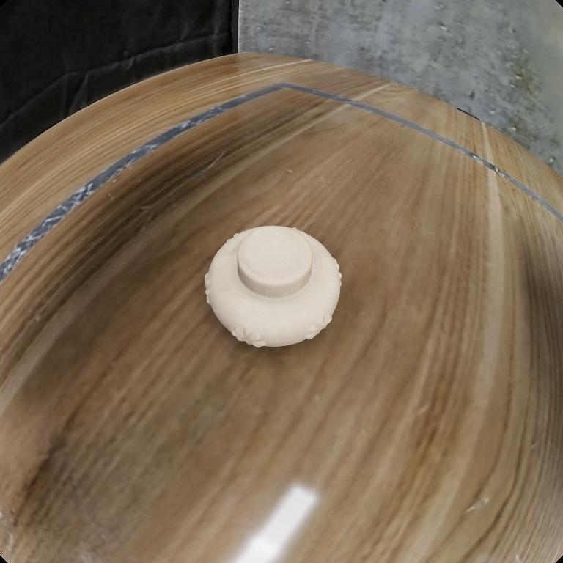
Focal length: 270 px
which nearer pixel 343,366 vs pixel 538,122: pixel 343,366
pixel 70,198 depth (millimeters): 146
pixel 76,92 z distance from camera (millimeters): 247
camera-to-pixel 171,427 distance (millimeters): 80
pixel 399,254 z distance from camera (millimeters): 128
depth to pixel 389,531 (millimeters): 60
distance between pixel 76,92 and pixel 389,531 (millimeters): 531
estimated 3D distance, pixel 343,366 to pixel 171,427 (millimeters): 67
